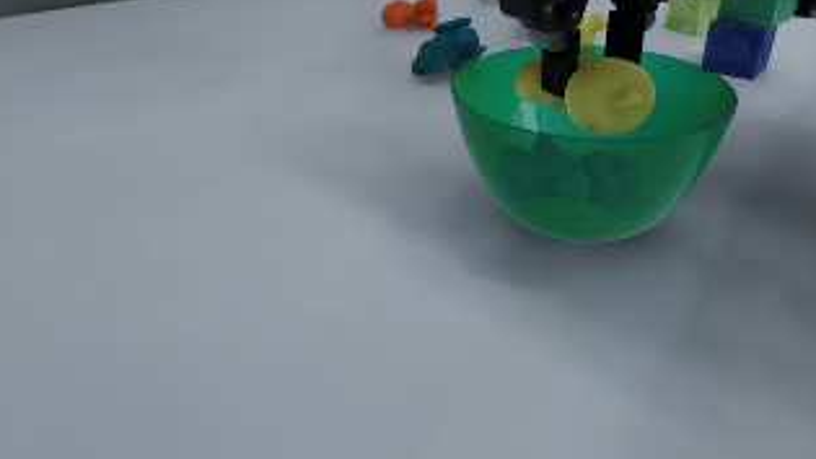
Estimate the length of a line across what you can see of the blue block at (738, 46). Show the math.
Actual span ≈ 5.5 cm
Edge pixels: (732, 77), (743, 23)
Span in pixels = √((743 - 732)² + (77 - 23)²) = 55 px
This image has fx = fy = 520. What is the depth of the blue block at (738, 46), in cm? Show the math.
Distance from the camera = focal length · actual span / span in pixels = 520 · 5.5 / 55 = 52.0 cm
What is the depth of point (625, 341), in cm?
22.9
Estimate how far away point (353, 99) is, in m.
0.50
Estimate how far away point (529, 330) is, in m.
0.23
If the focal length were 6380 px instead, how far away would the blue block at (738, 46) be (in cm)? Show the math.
Distance from the camera = focal length · actual span / span in pixels = 6380 · 5.5 / 55 = 638.0 cm
